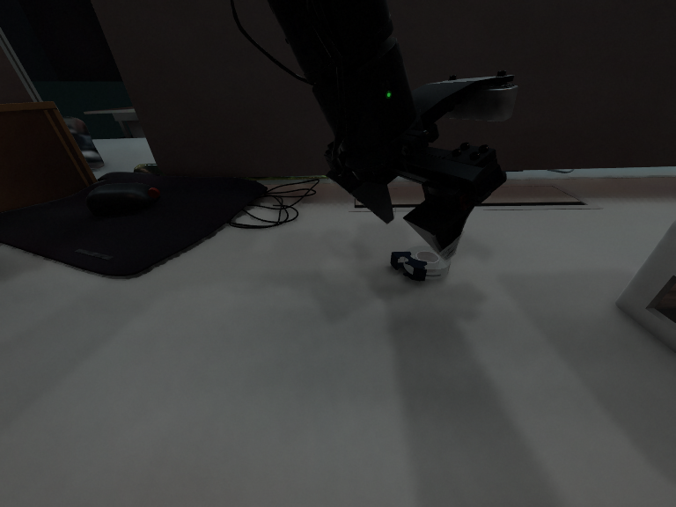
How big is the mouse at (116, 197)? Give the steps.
Physical span ≈ 12.3 cm
Opposite edges: (86, 202), (160, 192)
Span in the image = √((160 - 86)² + (202 - 192)²) = 75 px
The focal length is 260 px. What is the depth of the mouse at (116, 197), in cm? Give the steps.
Depth = focal length × physical span / span in the image = 260 × 12.3 / 75 = 42.6 cm
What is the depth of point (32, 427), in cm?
17.0
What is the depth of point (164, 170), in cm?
56.2
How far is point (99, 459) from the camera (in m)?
0.154
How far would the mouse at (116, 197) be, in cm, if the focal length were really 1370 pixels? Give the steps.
Depth = focal length × physical span / span in the image = 1370 × 12.3 / 75 = 224.7 cm
